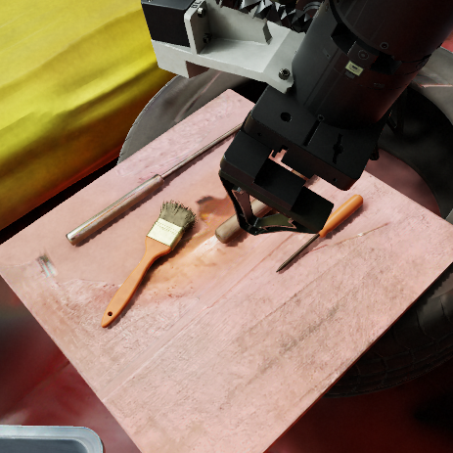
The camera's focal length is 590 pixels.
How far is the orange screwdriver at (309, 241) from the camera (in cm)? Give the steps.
Actual size ≈ 14.7 cm
Edges: (276, 272), (361, 195)
Size in the image = sqrt((361 - 276)^2 + (272 - 195)^2) = 115 px
Distance = focal length * actual size / size in the image = 590 * 14.7 / 115 = 75.4 cm
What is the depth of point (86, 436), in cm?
69.2
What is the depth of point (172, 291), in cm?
69.9
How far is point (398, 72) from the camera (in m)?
0.265
